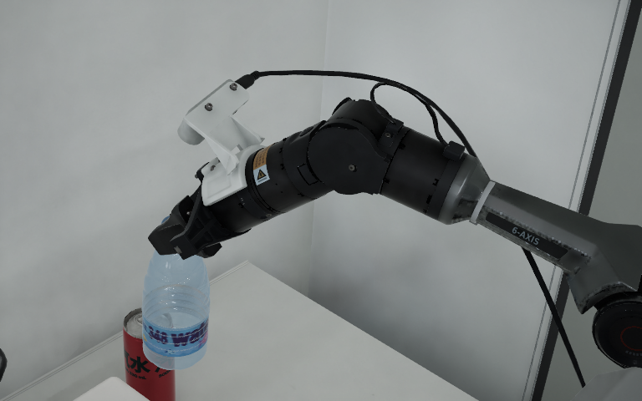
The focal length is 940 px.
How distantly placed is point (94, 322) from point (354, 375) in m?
0.344

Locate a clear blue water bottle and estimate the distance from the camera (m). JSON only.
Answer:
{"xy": [183, 305], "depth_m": 0.883}

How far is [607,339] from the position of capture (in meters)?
0.680

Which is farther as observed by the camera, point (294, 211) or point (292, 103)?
point (294, 211)

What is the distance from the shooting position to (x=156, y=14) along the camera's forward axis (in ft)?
3.558

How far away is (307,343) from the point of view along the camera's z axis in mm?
1268

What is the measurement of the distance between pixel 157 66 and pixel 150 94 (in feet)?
0.117

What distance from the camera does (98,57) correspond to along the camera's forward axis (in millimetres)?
1044

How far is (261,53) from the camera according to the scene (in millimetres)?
1251

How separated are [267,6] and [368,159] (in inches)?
22.46

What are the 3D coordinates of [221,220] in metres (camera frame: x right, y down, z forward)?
(-0.085, 0.017, 0.805)

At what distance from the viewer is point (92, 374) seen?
3.910 ft

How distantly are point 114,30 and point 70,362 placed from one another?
44.0 centimetres

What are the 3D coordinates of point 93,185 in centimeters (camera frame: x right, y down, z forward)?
(-27.1, -1.7, 111.6)

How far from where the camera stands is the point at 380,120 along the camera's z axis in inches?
28.79

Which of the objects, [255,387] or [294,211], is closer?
[255,387]

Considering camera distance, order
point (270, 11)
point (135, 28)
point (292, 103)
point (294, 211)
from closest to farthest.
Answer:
point (135, 28), point (270, 11), point (292, 103), point (294, 211)

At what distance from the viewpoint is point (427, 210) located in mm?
715
